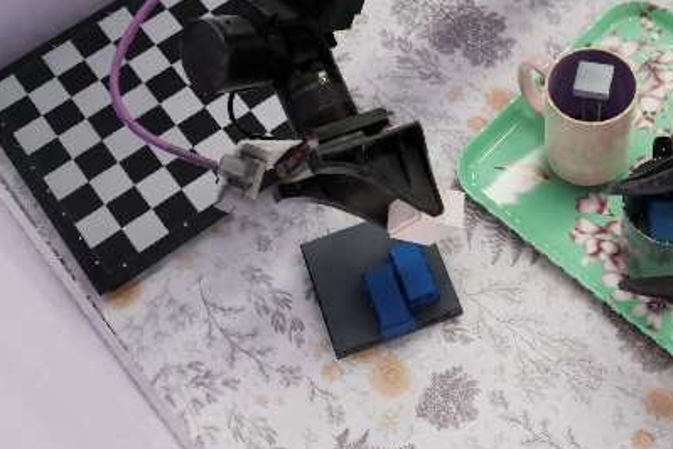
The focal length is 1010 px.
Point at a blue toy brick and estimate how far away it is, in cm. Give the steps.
Position in the image: (387, 311)
Edges: (376, 268), (400, 332)
Span in the image = sqrt((400 - 376)^2 + (332 - 268)^2) = 68 px
Real span: about 6.6 cm
Depth = focal length * real span / span in the image = 1010 * 6.6 / 68 = 98.0 cm
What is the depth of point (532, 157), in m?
1.034
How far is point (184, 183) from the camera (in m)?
1.034
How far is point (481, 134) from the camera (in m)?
1.034
